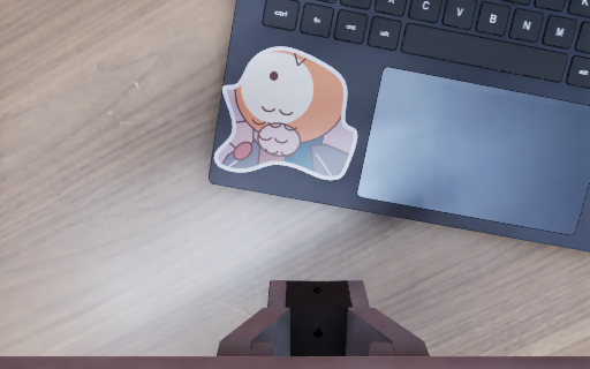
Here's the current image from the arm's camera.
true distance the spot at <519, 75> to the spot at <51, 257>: 11 in
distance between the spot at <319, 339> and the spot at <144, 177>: 7 in
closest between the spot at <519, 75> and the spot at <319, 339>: the spot at <319, 339>
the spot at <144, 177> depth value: 12 in
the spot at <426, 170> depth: 11 in
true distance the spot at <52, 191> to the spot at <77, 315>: 3 in
